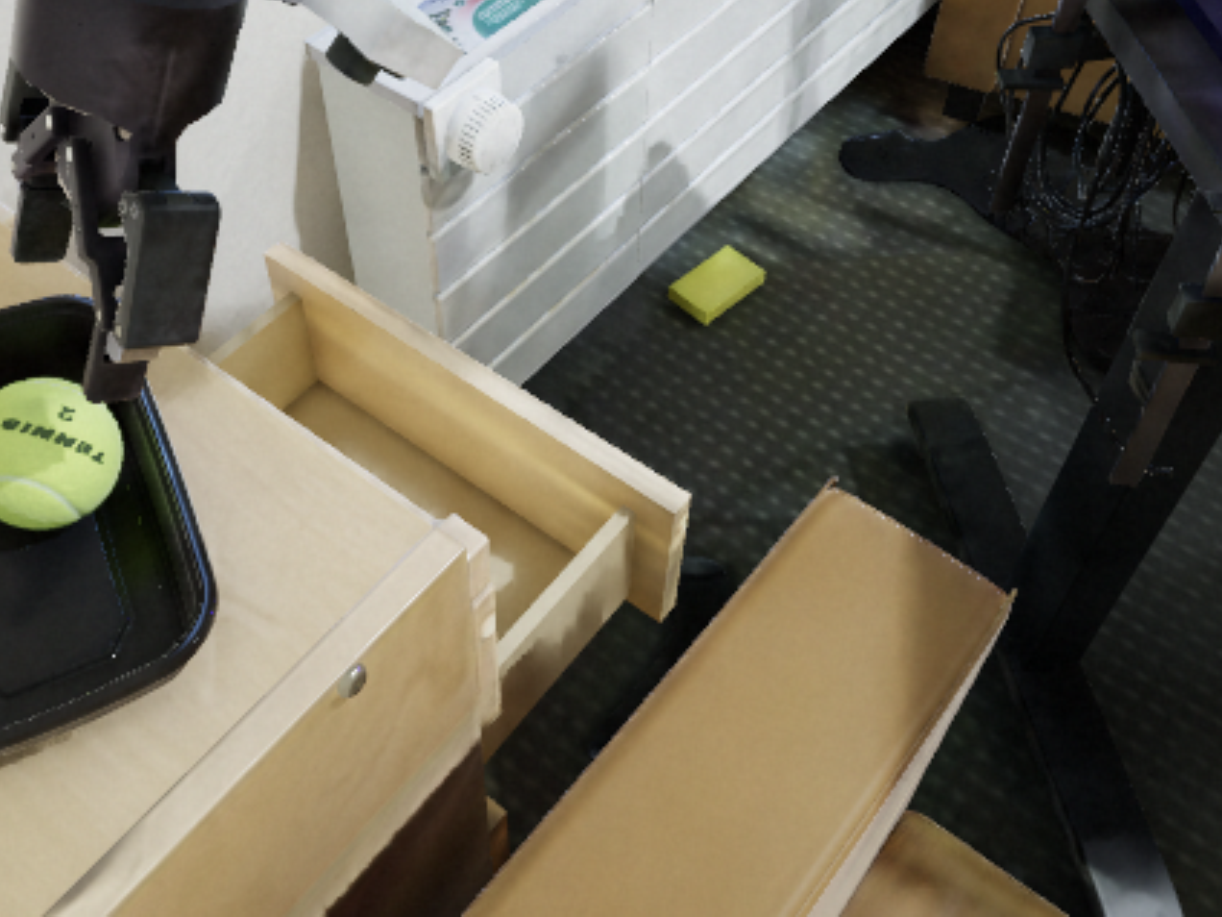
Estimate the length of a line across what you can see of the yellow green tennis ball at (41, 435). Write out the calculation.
Physical span: about 6.7 cm
Endpoints: (41, 374), (41, 529)
Span in the image = 529 - 374 = 155 px
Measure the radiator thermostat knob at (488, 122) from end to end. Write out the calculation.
Physical span: about 6.1 cm
Endpoints: (466, 167), (501, 96)
Span in the image = sqrt((501 - 466)^2 + (167 - 96)^2) = 79 px
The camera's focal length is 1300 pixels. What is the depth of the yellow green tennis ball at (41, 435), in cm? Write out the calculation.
Depth = focal length * physical span / span in the image = 1300 * 6.7 / 155 = 56.2 cm
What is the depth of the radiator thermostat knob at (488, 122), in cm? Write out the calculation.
Depth = focal length * physical span / span in the image = 1300 * 6.1 / 79 = 100.4 cm
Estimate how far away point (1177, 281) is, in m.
0.926
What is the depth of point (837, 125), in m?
1.917
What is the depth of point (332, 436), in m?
1.034
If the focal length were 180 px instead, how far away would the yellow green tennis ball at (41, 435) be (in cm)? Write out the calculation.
Depth = focal length * physical span / span in the image = 180 * 6.7 / 155 = 7.8 cm
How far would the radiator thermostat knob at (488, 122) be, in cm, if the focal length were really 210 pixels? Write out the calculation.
Depth = focal length * physical span / span in the image = 210 * 6.1 / 79 = 16.2 cm
